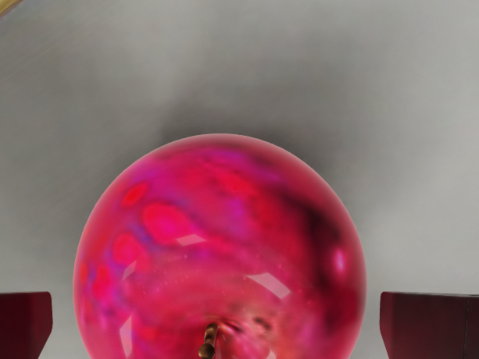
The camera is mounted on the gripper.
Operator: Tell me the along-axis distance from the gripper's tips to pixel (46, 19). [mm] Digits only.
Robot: 40
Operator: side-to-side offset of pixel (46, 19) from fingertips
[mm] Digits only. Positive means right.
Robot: -53
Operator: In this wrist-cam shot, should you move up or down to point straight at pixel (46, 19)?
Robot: up
